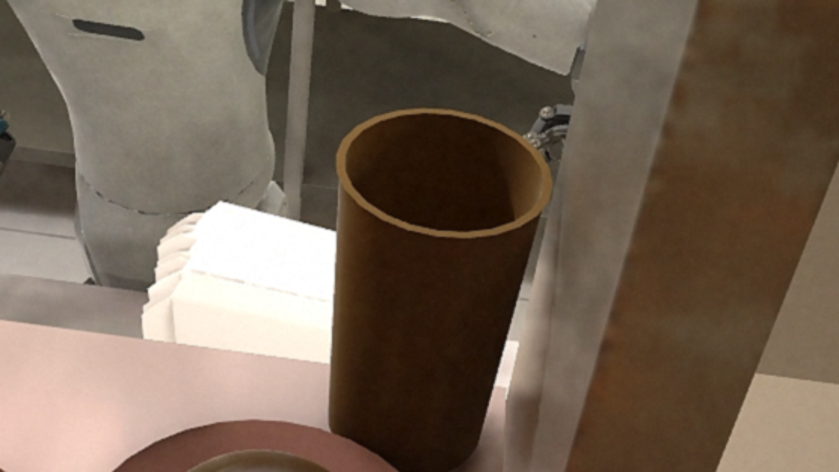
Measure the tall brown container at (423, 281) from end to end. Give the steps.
Actual span ≈ 16.7 cm
Opposite edges: (364, 447), (461, 112)
Apparent span = √((461 − 364)² + (447 − 112)²) = 349 px
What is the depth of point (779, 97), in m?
0.38
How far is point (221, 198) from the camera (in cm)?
153.4
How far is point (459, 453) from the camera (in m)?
0.69
